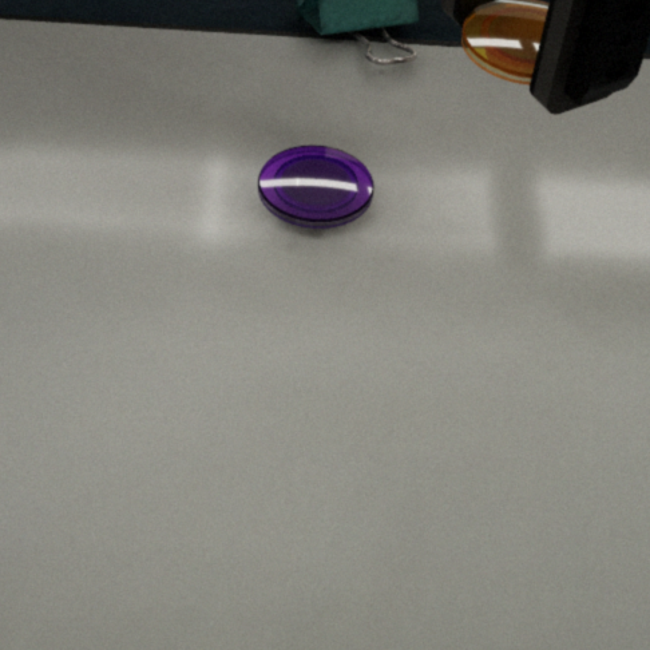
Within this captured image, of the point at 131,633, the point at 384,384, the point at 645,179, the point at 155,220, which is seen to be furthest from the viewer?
the point at 645,179

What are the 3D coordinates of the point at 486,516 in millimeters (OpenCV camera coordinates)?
(35, 42, 321)

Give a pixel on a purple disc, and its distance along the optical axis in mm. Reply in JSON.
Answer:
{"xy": [325, 186], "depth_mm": 382}

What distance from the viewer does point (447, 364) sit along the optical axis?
1.152 ft

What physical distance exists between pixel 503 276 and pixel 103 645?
5.59 inches

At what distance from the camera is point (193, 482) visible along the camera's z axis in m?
0.322

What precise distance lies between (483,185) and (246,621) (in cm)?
15.0

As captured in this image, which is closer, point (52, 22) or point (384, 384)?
point (384, 384)

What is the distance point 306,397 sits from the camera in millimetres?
341

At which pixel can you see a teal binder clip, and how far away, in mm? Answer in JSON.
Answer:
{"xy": [365, 6], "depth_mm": 435}

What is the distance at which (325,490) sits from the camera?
323mm

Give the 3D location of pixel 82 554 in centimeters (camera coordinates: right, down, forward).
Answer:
(-5.0, 4.8, 30.7)

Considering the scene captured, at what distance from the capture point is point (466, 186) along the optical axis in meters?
0.396

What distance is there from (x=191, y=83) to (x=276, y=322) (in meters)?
0.095

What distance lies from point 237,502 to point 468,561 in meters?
0.051

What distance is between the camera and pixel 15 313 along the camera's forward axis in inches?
13.87

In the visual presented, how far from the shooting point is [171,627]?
0.296 metres

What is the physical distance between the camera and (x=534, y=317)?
1.194ft

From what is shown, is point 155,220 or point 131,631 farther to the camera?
point 155,220
